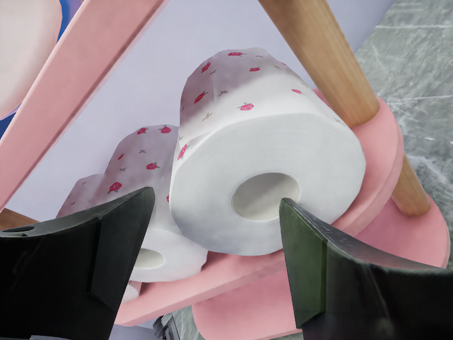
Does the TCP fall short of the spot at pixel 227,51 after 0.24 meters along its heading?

No

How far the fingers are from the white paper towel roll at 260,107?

0.053 meters

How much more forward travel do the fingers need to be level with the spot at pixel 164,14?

0.343 meters

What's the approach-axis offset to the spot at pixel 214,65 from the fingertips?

0.084 meters

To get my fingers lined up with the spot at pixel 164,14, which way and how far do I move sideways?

Left 0.111 meters

